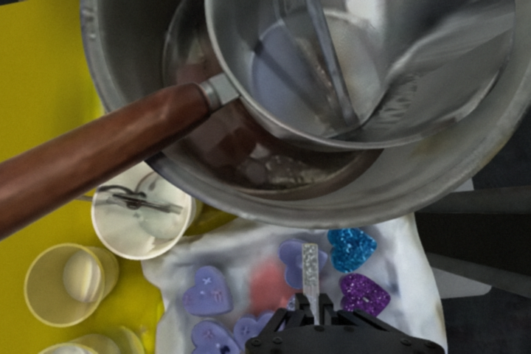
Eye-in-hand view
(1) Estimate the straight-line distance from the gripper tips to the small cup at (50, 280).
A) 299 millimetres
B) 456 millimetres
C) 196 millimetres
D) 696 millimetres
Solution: C
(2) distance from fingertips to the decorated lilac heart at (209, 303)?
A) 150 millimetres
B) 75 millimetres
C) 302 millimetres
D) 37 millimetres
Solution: B
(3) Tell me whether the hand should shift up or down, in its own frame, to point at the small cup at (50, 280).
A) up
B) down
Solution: A
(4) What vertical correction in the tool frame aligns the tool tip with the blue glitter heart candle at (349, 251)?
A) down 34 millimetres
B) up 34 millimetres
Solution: B
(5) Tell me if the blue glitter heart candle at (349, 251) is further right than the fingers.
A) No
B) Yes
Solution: B
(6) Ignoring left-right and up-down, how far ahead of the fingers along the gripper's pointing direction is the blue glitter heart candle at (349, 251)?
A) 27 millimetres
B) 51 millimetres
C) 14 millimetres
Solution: C
